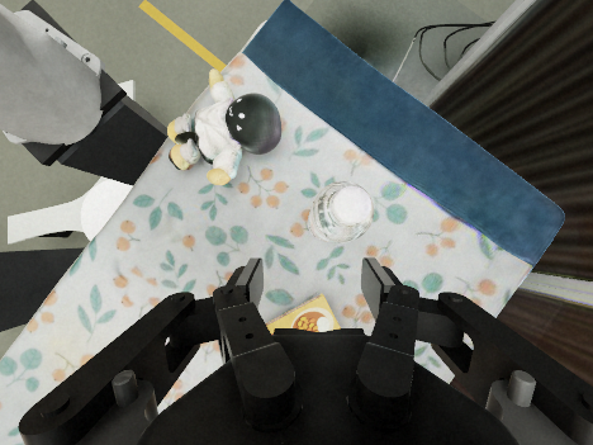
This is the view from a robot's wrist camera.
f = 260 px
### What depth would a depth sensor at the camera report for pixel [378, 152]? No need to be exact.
approx. 0.42 metres

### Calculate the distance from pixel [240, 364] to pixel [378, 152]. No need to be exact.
approx. 0.42 metres

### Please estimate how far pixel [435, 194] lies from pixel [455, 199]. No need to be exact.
approx. 0.03 metres

